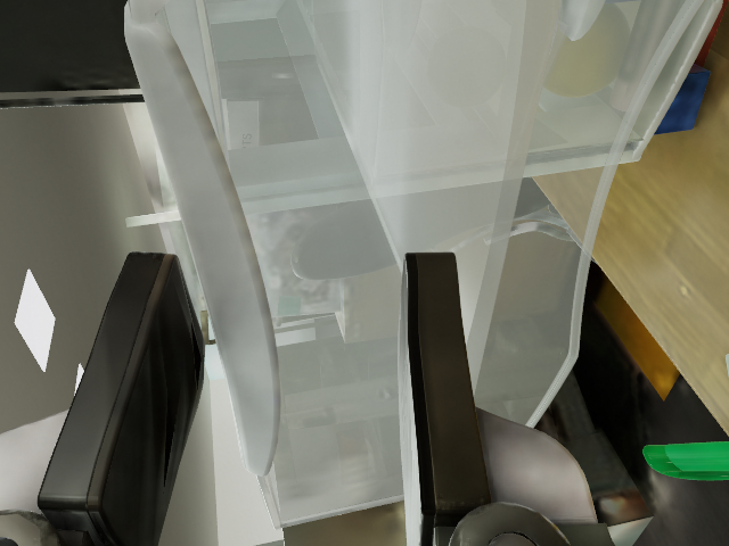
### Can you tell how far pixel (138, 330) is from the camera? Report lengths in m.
0.074

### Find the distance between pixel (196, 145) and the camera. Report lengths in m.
0.065

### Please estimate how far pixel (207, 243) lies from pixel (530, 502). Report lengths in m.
0.047

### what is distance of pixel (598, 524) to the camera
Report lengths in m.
0.062

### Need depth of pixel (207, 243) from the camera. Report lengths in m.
0.074

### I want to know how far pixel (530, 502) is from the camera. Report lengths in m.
0.063

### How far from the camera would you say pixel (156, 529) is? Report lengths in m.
0.076

